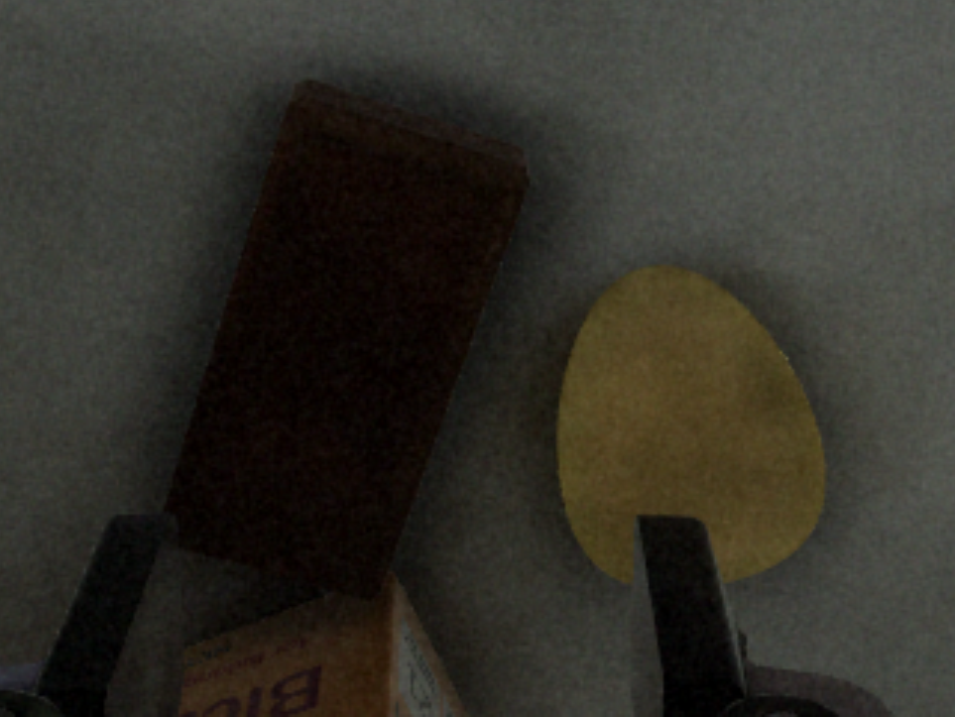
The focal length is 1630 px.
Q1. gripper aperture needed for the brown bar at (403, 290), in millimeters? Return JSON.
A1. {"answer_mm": 33}

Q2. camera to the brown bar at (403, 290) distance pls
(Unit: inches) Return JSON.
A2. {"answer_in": 8.4}

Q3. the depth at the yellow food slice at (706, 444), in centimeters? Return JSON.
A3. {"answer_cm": 22.1}

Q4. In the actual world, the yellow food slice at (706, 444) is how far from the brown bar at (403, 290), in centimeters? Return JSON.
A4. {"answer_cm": 4.7}

